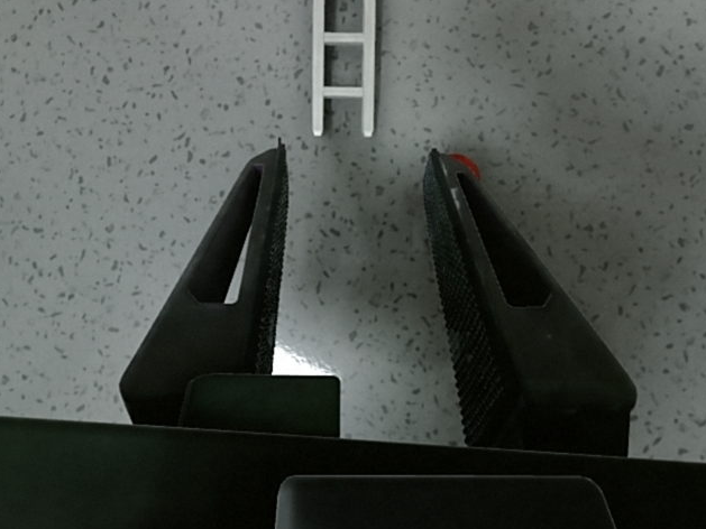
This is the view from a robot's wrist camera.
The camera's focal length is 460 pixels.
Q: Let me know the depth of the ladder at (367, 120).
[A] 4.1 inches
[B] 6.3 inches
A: B
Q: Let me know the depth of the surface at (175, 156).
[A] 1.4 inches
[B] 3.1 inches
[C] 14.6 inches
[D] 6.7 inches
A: D
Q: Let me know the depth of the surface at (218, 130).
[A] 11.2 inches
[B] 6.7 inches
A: B
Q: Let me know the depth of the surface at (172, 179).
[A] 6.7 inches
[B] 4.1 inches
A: A
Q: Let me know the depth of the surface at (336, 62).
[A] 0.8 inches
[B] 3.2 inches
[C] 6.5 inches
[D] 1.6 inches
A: C
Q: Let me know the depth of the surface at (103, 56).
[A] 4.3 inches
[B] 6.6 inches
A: B
